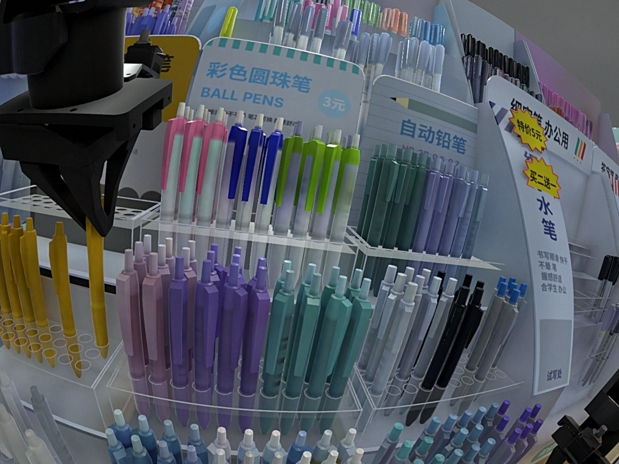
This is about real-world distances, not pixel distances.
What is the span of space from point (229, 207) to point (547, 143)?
1.528ft

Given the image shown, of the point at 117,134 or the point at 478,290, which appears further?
the point at 478,290

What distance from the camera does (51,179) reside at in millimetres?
122

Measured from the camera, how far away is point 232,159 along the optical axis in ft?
0.716

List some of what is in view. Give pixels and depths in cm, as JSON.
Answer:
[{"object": "white pen", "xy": [4, 384], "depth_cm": 10.6}, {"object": "green-topped ballpoint pen", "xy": [342, 207], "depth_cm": 24.2}, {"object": "teal ballpoint pen", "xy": [278, 349], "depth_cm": 17.5}, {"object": "light grey pen", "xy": [397, 323], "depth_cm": 18.9}, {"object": "pink topped ballpoint pen", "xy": [213, 145], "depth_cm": 21.4}, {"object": "blue-topped ballpoint pen", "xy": [231, 179], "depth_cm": 22.0}]

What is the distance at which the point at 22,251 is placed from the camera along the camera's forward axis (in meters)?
0.154

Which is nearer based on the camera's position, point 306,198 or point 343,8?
point 306,198

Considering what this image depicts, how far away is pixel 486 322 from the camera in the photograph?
0.232 m

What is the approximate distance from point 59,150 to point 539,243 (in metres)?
0.386

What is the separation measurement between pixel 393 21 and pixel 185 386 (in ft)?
1.636

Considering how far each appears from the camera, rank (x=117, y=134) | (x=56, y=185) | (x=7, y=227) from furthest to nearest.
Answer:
(x=7, y=227)
(x=56, y=185)
(x=117, y=134)

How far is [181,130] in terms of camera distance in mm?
208

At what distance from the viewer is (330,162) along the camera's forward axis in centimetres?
22.8

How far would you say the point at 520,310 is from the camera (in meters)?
0.231

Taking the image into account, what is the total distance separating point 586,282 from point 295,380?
0.485 meters

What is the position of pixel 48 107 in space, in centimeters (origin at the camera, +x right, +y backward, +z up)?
(-12.4, -9.6, 5.9)

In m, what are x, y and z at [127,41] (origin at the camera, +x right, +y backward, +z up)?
(-0.194, -0.234, 0.203)

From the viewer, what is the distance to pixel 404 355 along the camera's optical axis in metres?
0.235
